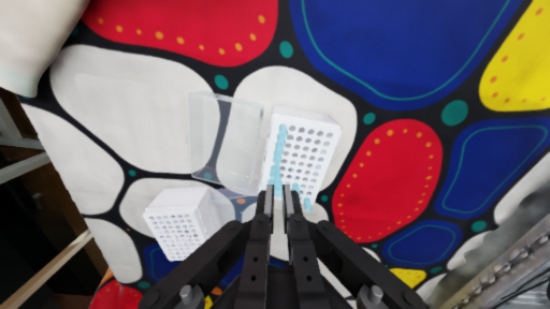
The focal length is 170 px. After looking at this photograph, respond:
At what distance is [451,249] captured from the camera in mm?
378

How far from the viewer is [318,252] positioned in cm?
11.6

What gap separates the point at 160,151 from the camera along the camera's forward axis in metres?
0.271

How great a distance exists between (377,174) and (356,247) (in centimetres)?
22.7

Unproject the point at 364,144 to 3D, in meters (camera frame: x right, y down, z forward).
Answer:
(0.136, -0.015, 0.264)

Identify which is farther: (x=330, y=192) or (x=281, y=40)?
(x=330, y=192)

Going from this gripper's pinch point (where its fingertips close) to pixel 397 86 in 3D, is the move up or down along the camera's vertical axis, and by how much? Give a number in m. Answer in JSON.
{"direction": "up", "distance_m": 0.127}

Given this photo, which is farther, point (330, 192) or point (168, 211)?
point (330, 192)

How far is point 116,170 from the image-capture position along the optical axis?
0.941ft

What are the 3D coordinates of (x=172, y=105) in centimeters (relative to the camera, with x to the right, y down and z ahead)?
(-14.1, -6.7, 23.8)

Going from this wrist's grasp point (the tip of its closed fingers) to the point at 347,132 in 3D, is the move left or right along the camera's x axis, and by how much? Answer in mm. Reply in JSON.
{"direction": "right", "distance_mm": 104}

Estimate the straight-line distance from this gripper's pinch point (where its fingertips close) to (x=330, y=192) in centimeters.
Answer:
18.0

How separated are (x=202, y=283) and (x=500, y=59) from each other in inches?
15.02

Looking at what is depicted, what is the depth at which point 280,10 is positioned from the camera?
190 millimetres

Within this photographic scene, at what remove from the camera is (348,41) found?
7.99 inches

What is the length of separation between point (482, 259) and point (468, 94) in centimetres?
37.8

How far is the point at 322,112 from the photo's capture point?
0.241 metres

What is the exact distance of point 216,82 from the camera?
0.735 feet

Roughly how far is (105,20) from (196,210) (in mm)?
252

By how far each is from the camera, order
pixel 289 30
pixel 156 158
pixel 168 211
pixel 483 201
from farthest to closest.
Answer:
1. pixel 483 201
2. pixel 156 158
3. pixel 168 211
4. pixel 289 30

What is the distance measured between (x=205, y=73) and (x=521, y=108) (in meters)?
0.428

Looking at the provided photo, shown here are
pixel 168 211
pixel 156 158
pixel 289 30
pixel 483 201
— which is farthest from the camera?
pixel 483 201

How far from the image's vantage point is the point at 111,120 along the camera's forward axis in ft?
0.814

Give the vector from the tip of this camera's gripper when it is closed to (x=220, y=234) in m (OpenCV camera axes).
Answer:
(-0.037, 0.011, -0.049)

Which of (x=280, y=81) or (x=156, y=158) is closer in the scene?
(x=280, y=81)

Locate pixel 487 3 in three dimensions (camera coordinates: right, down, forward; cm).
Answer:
(22.8, -16.2, 18.7)
